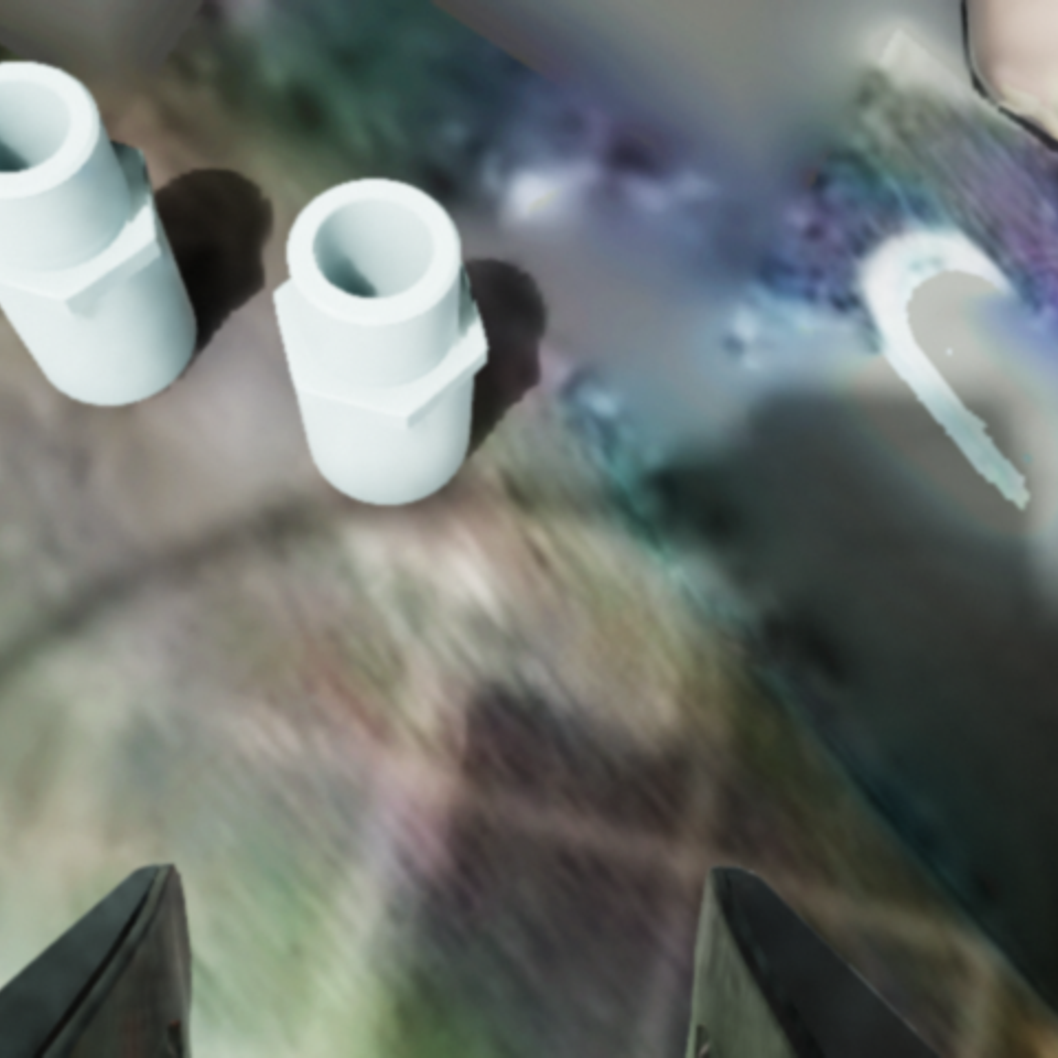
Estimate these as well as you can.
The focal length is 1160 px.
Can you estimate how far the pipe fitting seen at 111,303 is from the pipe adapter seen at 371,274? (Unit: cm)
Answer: Roughly 4 cm
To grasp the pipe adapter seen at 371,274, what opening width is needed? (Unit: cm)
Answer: Roughly 3 cm
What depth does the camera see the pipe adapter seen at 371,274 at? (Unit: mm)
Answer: Roughly 189 mm
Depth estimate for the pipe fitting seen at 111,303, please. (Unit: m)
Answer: Roughly 0.19 m
